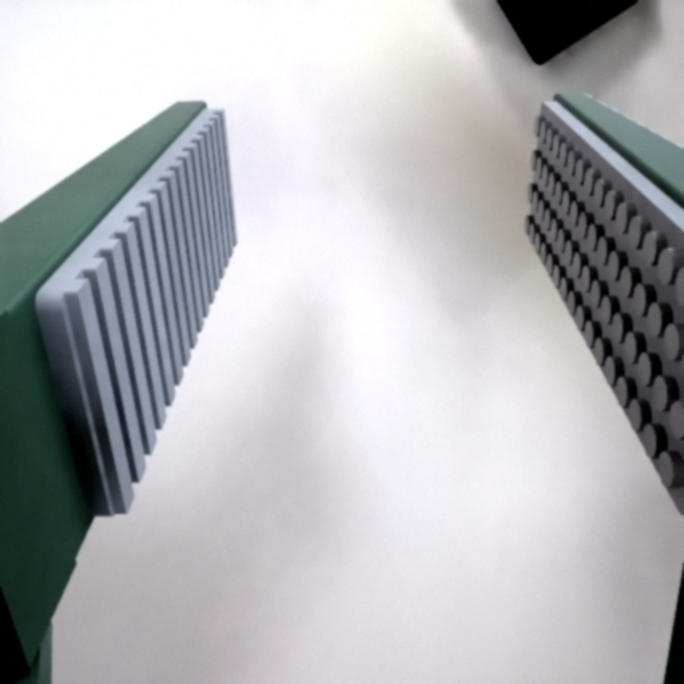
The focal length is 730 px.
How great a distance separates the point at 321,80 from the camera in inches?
9.62

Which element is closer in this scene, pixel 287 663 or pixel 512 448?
pixel 287 663

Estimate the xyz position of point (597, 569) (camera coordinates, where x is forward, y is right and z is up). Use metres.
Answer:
(0.272, 0.095, -0.085)

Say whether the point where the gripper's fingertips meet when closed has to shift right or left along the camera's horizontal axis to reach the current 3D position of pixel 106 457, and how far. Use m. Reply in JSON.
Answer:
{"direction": "left", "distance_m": 0.026}

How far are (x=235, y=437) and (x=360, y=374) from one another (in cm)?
4.7

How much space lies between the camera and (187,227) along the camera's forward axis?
0.286 feet

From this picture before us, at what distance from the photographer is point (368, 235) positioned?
0.243 m

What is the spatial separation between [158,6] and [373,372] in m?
0.129

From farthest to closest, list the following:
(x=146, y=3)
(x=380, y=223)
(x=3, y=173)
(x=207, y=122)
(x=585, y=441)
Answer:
1. (x=585, y=441)
2. (x=380, y=223)
3. (x=146, y=3)
4. (x=3, y=173)
5. (x=207, y=122)

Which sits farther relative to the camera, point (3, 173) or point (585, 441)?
point (585, 441)

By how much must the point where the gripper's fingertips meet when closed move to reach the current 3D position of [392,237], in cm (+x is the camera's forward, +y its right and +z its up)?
(13.2, 1.1, 0.9)

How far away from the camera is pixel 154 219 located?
0.241 feet

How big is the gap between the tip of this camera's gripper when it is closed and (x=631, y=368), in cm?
5.7

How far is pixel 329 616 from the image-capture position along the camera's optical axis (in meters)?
0.213

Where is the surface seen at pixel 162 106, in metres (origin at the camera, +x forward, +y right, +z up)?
(0.213, -0.052, 0.069)

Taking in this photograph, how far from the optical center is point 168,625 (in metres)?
0.189

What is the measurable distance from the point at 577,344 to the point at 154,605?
18.5cm

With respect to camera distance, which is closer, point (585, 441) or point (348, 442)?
point (348, 442)

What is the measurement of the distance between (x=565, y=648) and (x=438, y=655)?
56mm

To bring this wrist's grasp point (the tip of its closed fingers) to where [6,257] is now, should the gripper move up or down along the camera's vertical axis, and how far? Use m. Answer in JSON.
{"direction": "down", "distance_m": 0.020}

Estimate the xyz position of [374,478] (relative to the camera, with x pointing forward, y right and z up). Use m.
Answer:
(0.229, 0.010, -0.043)

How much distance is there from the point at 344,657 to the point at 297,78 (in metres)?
0.181

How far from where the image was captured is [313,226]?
233 millimetres

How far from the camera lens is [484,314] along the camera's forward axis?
0.867 feet

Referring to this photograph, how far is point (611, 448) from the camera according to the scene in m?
0.287

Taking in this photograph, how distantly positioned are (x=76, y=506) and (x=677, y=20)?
1.310 feet

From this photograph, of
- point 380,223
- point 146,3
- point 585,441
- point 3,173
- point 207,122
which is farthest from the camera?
point 585,441
